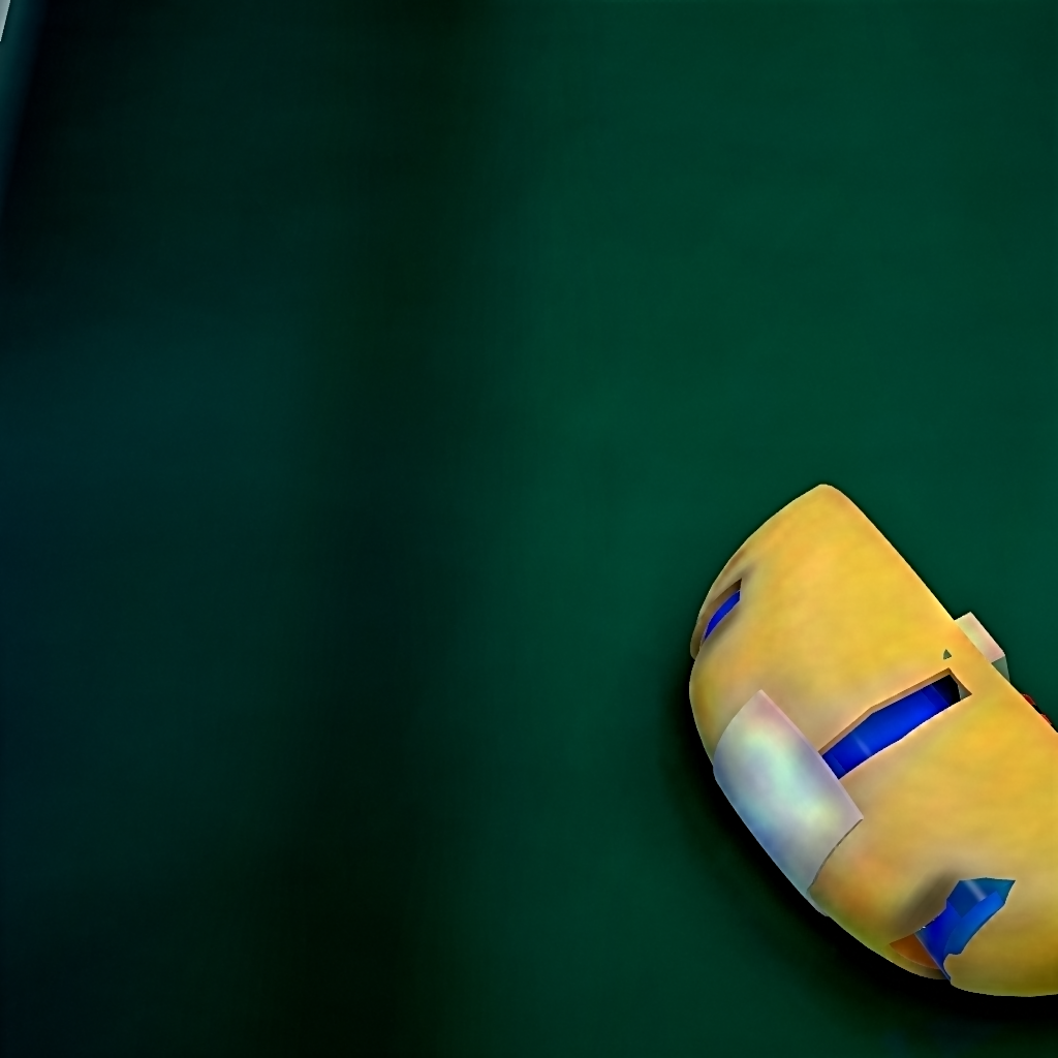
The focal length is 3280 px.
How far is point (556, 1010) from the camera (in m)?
0.433
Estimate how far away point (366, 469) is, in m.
0.518
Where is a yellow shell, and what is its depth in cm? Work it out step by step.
Position in the image: (890, 763)
Opposite edges: (778, 866), (1009, 677)
Span in the image = √((1009 − 778)² + (866 − 677)²) = 298 px
Physical span ≈ 4.0 cm
Distance = focal length × physical span ÷ span in the image = 3280 × 4.0 ÷ 298 = 44.0 cm
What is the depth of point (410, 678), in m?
0.482
